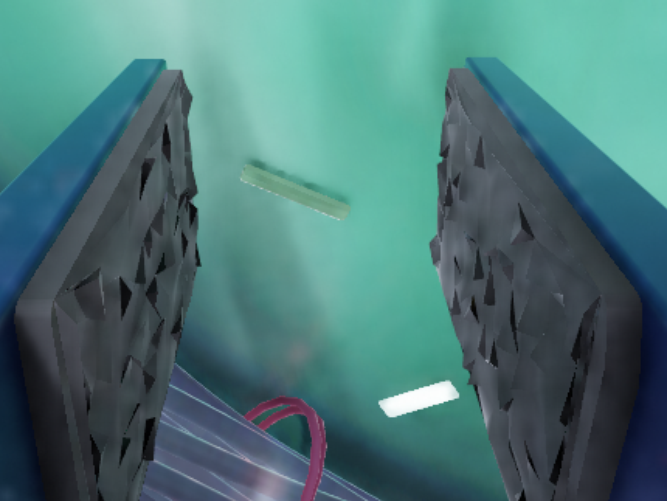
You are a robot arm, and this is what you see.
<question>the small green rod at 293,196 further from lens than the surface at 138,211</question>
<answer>yep</answer>
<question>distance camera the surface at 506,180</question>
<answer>6.1cm</answer>
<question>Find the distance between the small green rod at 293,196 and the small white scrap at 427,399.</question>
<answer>4.7cm</answer>
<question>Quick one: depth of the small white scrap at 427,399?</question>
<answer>13.9cm</answer>
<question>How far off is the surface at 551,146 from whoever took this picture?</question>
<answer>6.1cm</answer>
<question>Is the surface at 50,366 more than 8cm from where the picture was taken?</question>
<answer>nope</answer>
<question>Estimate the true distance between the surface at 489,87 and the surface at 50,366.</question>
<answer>5.1cm</answer>
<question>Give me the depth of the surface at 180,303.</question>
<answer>8.1cm</answer>
